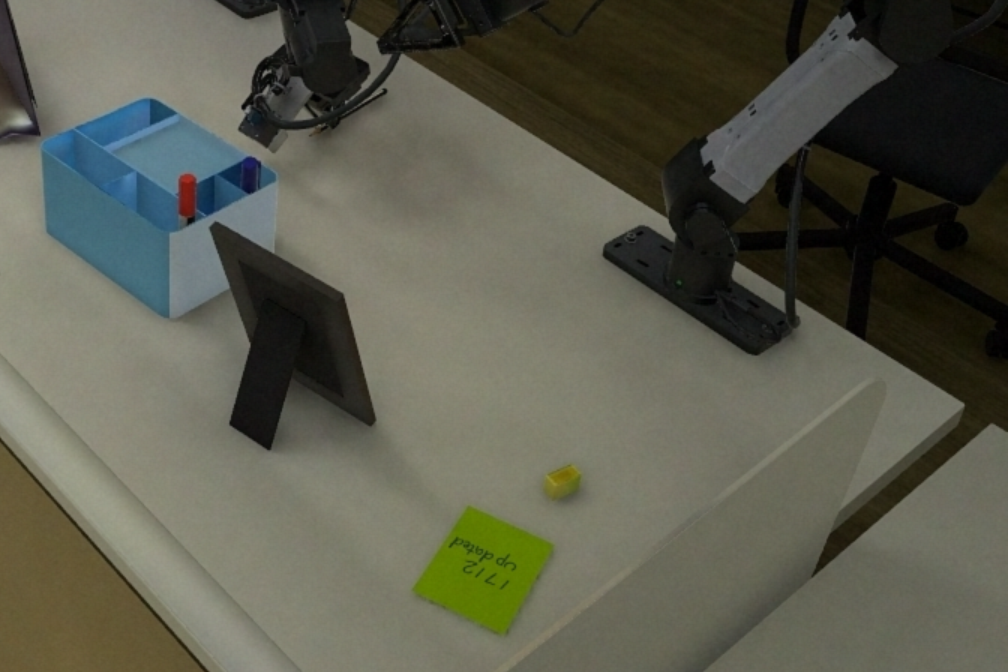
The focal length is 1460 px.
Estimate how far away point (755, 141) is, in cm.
135.4
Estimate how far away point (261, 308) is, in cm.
121.9
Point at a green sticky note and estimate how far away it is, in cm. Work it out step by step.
Position in the image: (483, 570)
Edge pixels: (441, 544), (527, 592)
Size in the image = √((527 − 441)² + (592 − 544)²) = 98 px
Physical size ≈ 7.8 cm
Distance from the camera = focal length × physical size / size in the image = 1460 × 7.8 / 98 = 116.2 cm
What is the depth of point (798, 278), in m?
3.112
